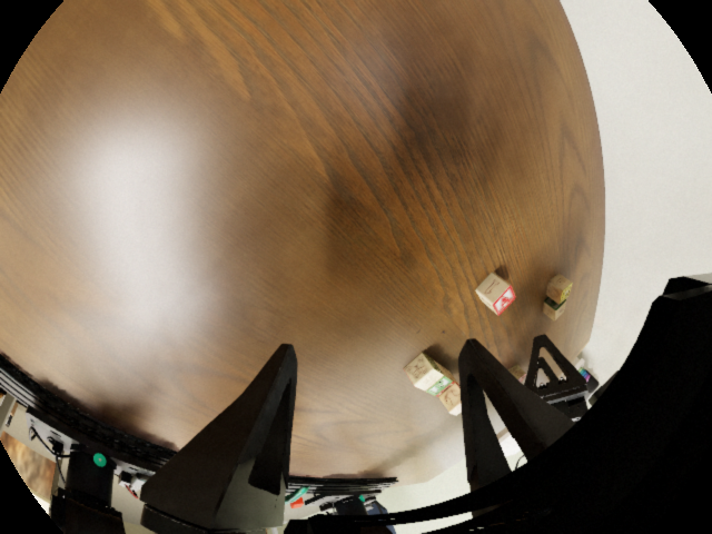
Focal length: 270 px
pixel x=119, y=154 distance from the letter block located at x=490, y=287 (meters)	0.34
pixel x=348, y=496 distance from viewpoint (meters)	0.43
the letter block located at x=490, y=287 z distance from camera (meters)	0.27
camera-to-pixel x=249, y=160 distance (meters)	0.15
